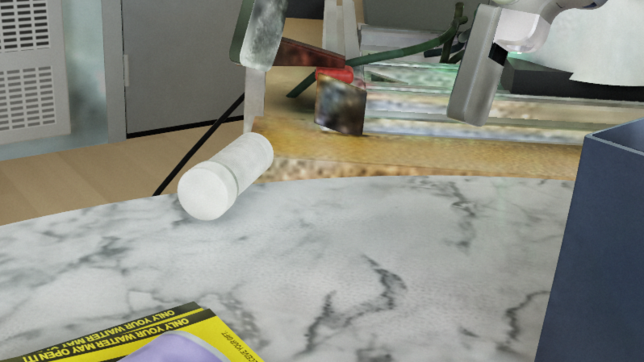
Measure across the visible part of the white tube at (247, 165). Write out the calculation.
Physical span ≈ 2.8 cm
Opposite edges: (230, 144), (257, 178)
Apparent span = √((257 - 230)² + (178 - 144)²) = 43 px
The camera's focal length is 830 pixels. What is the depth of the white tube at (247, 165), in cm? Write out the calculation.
Depth = focal length · physical span / apparent span = 830 · 2.8 / 43 = 54.0 cm
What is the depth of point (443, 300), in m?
0.42
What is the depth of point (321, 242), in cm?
46.9
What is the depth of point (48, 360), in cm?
34.5
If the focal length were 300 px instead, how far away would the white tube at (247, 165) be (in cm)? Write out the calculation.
Depth = focal length · physical span / apparent span = 300 · 2.8 / 43 = 19.5 cm
